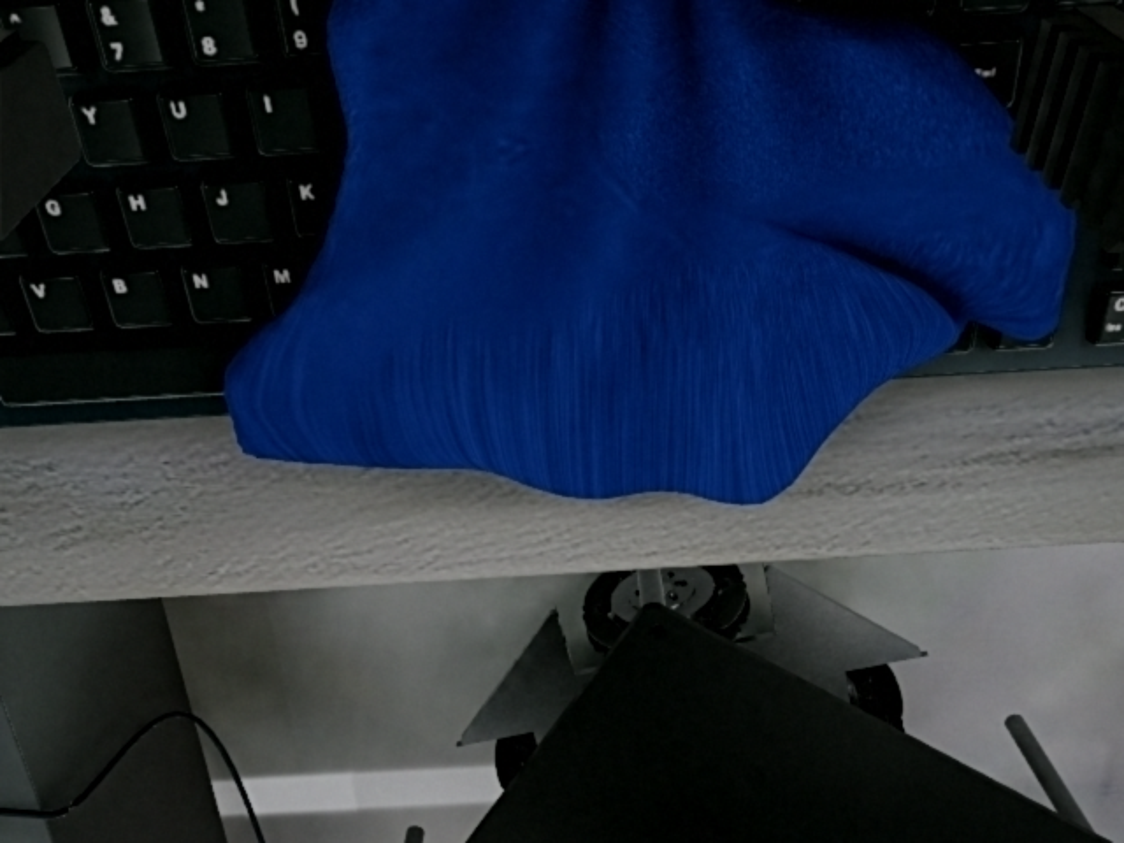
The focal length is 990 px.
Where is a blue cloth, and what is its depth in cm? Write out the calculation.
Position in the image: (764, 150)
Edges: (325, 237), (1069, 264)
Apparent span = sqrt((1069 - 325)^2 + (264 - 237)^2) = 744 px
Actual span: about 15.8 cm
Depth = focal length * actual span / apparent span = 990 * 15.8 / 744 = 21.0 cm
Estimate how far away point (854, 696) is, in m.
1.07
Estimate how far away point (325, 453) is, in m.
0.24
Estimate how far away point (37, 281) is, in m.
0.23
